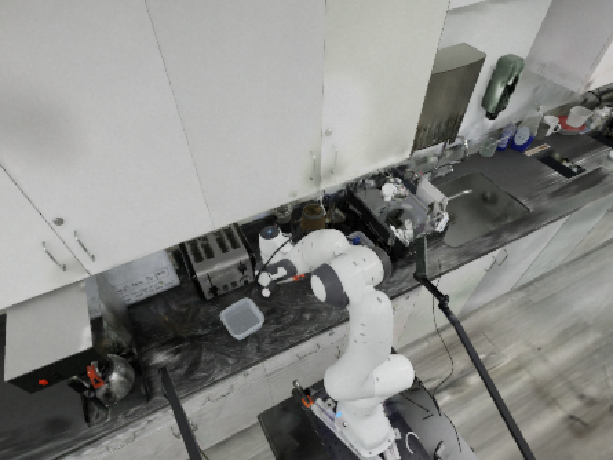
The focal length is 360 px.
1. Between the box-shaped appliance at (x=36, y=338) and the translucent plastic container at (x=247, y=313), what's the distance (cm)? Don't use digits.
Seventy-four centimetres
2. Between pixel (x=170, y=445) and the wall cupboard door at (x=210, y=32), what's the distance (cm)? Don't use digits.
One hundred sixty-two centimetres
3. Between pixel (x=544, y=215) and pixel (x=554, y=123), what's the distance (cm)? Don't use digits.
Seventy-five centimetres
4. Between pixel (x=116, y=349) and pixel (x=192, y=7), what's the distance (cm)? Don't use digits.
One hundred sixteen centimetres
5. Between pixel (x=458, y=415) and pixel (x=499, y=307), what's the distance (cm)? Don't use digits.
Eighty-five centimetres
